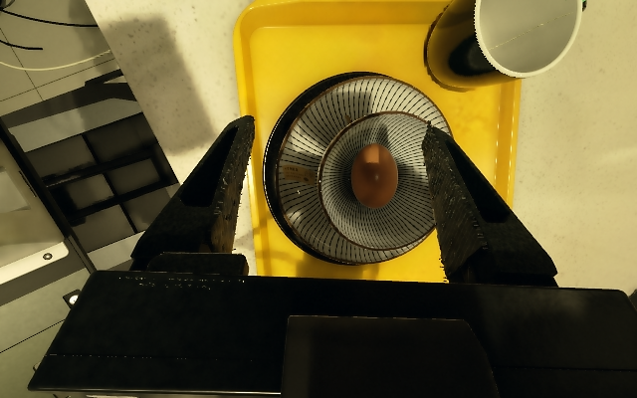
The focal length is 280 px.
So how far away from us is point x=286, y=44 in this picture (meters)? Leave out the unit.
0.279
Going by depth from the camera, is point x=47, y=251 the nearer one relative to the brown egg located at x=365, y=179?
no
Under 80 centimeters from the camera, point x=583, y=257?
yes
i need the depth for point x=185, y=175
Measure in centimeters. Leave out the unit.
29.3
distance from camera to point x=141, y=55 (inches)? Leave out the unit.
10.5
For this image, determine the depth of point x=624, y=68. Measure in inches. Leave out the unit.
13.2
